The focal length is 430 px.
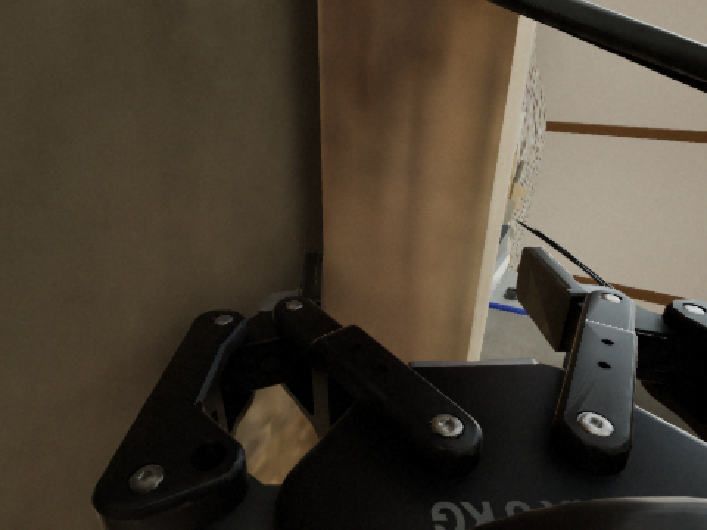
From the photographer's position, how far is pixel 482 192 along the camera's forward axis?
0.121 meters

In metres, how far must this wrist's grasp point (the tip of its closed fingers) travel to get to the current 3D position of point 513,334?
0.369

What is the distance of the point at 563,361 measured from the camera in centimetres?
47.7

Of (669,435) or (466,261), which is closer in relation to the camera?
(669,435)

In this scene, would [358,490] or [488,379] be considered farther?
[488,379]

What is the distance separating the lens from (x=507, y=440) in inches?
3.14

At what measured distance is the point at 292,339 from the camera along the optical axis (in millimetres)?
109

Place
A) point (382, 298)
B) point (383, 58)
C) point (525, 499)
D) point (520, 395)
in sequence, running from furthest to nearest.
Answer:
1. point (382, 298)
2. point (383, 58)
3. point (520, 395)
4. point (525, 499)

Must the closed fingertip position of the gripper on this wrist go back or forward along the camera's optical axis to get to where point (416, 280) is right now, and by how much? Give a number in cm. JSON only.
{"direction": "back", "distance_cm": 3.4}

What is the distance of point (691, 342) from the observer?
113 millimetres

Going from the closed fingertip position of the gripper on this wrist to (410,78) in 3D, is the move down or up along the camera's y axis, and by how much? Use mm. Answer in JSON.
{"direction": "up", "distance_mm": 49}

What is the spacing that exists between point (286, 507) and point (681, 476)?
6.5 centimetres

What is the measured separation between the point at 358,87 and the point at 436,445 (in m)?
0.095

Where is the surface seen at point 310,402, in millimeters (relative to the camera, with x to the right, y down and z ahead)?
(-12, 37, 116)

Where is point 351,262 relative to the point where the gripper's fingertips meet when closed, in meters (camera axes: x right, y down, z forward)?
(-0.026, 0.000, -0.027)

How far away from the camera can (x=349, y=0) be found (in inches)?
4.45

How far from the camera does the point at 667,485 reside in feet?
0.235

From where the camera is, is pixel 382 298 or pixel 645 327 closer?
pixel 645 327

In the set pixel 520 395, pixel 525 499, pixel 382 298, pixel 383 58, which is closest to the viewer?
pixel 525 499

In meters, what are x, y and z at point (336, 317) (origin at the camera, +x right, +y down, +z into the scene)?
(-0.006, 0.019, 0.158)

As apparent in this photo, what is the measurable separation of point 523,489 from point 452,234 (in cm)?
7.4

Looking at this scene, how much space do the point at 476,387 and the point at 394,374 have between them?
0.020 m

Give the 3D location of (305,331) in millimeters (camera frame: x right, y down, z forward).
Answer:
(-12, 17, 107)

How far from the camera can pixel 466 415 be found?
0.076 m

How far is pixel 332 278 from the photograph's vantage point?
0.151 meters

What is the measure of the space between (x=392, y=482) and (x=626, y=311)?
0.081 m

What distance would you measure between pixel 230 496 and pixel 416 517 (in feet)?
0.100
